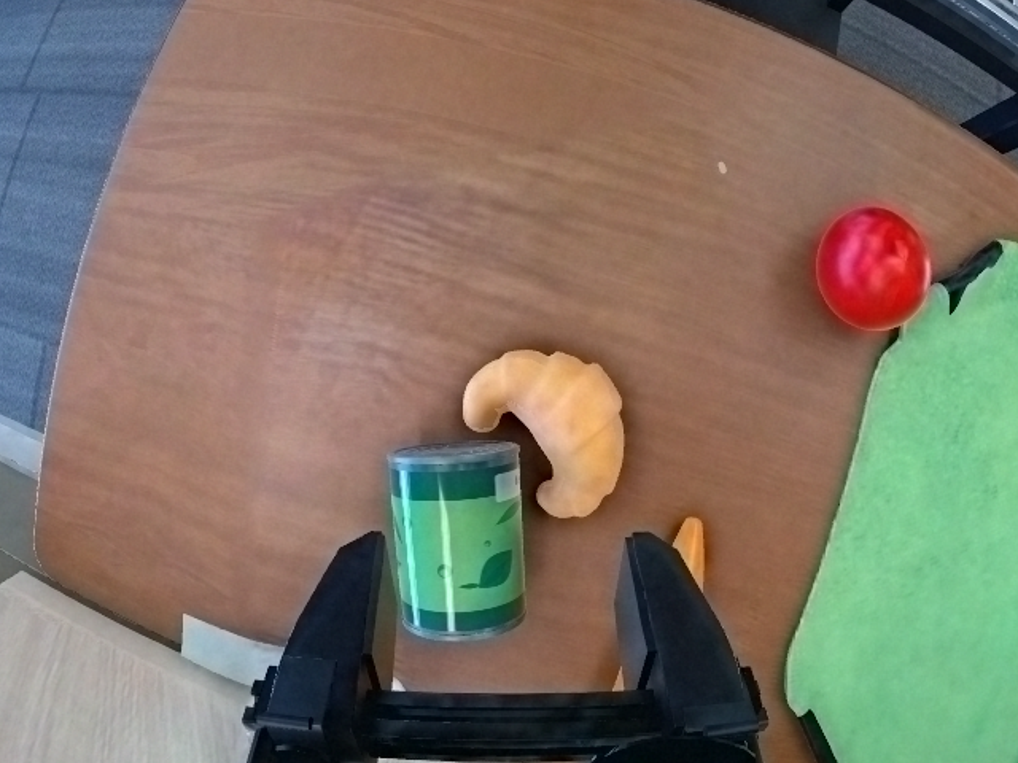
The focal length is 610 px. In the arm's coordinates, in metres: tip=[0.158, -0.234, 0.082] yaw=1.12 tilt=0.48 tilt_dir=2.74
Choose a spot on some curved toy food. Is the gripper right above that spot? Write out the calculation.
Curved toy food: at (582, 437)
Where the gripper would land: (512, 512)
Gap right in the picture ≈ 0.023 m
Gap up in the picture ≈ 0.023 m
Picture right, in the arm's axes = (cos(yaw), sin(yaw)) = (cos(1.12), sin(1.12)) = (0.436, 0.900)
Picture up, in the arm's axes = (-sin(yaw), cos(yaw)) = (-0.900, 0.436)
Move = gap right · picture right + gap up · picture up = 0.023 · (0.436, 0.900) + 0.023 · (-0.900, 0.436) = (-0.011, 0.031) m
Goal = tip + move = (0.158, -0.234) + (-0.011, 0.031) = (0.147, -0.203) m
Length of the move = √((-0.011)² + 0.031²) = 0.033 m
Lined up (within 0.02 m)? 0.033 ≥ 0.02, so no
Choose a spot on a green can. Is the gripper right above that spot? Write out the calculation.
Green can: at (473, 499)
Where the gripper would land: (512, 512)
Gap right in the picture ≈ -0.012 m
Gap up in the picture ≈ 0.006 m
Picture right, in the arm's axes = (cos(yaw), sin(yaw)) = (cos(1.12), sin(1.12)) = (0.436, 0.900)
Picture up, in the arm's axes = (-sin(yaw), cos(yaw)) = (-0.900, 0.436)
Move = gap right · picture right + gap up · picture up = -0.012 · (0.436, 0.900) + 0.006 · (-0.900, 0.436) = (-0.011, -0.008) m
Goal = tip + move = (0.158, -0.234) + (-0.011, -0.008) = (0.147, -0.242) m
Length of the move = √((-0.011)² + (-0.008)²) = 0.014 m
Lined up (within 0.02 m)? 0.014 < 0.02, so yes
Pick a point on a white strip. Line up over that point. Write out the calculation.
White strip: at (225, 662)
Where the gripper would land: (512, 512)
Gap right in the picture ≈ -0.127 m
Gap up in the picture ≈ -0.078 m
Picture right, in the arm's axes = (cos(yaw), sin(yaw)) = (cos(1.12), sin(1.12)) = (0.436, 0.900)
Picture up, in the arm's axes = (-sin(yaw), cos(yaw)) = (-0.900, 0.436)
Move = gap right · picture right + gap up · picture up = -0.127 · (0.436, 0.900) + (-0.078) · (-0.900, 0.436) = (0.015, -0.148) m
Goal = tip + move = (0.158, -0.234) + (0.015, -0.148) = (0.173, -0.382) m
Length of the move = √(0.015² + (-0.148)²) = 0.149 m
Lined up before the move (within 0.02 m)? 0.149 ≥ 0.02, so no
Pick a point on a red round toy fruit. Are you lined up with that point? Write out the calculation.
Red round toy fruit: at (858, 267)
Where the gripper would land: (512, 512)
Gap right in the picture ≈ 0.119 m
Gap up in the picture ≈ 0.083 m
Picture right, in the arm's axes = (cos(yaw), sin(yaw)) = (cos(1.12), sin(1.12)) = (0.436, 0.900)
Picture up, in the arm's axes = (-sin(yaw), cos(yaw)) = (-0.900, 0.436)
Move = gap right · picture right + gap up · picture up = 0.119 · (0.436, 0.900) + 0.083 · (-0.900, 0.436) = (-0.023, 0.143) m
Goal = tip + move = (0.158, -0.234) + (-0.023, 0.143) = (0.135, -0.091) m
Length of the move = √((-0.023)² + 0.143²) = 0.145 m
Lined up (within 0.02 m)? 0.145 ≥ 0.02, so no
